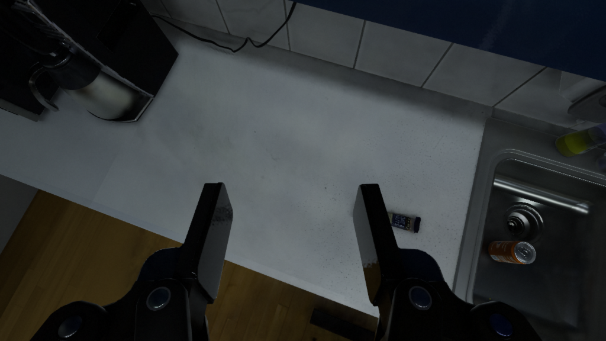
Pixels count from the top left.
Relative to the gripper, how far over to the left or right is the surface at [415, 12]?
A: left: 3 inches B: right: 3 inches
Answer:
B
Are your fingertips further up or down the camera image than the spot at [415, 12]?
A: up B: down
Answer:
B
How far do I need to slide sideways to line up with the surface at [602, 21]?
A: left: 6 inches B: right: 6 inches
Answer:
B
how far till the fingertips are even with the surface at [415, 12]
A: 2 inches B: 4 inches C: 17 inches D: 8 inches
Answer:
B
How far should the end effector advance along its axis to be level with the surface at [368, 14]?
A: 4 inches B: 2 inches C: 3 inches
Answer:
A
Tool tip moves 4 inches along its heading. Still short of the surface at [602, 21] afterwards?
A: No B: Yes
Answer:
A
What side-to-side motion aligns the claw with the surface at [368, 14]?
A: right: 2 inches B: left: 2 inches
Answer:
A
